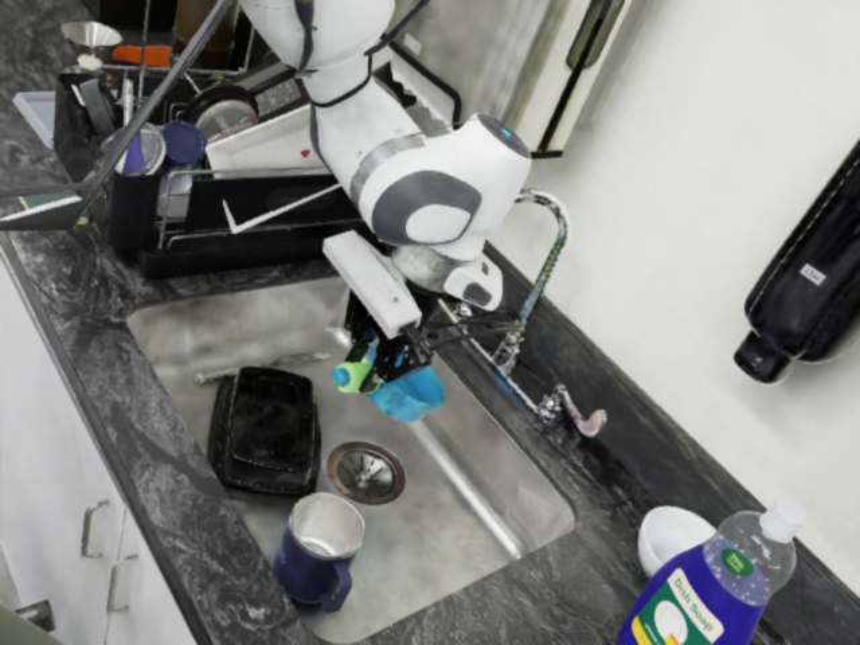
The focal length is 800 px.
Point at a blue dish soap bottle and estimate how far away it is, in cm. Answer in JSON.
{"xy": [706, 579], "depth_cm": 75.2}
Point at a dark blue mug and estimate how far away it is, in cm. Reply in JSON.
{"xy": [333, 527], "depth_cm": 98.8}
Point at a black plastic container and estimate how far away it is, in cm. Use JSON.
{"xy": [284, 450], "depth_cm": 105.8}
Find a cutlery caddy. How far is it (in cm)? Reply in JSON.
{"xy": [135, 199], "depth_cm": 100.0}
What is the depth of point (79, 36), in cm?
143.0
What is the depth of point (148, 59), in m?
1.553
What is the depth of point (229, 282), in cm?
113.3
